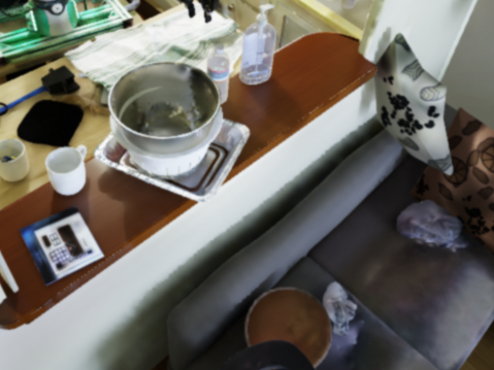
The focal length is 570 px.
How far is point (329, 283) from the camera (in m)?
2.000
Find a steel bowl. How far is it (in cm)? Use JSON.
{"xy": [179, 96], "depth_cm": 147.2}
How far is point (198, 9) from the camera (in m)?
2.178
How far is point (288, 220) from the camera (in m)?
1.923
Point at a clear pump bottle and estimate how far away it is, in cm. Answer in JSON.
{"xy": [256, 51], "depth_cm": 162.8}
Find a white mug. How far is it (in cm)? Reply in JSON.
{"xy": [21, 165], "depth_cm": 152.4}
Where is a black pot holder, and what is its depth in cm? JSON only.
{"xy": [47, 114], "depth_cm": 172.8}
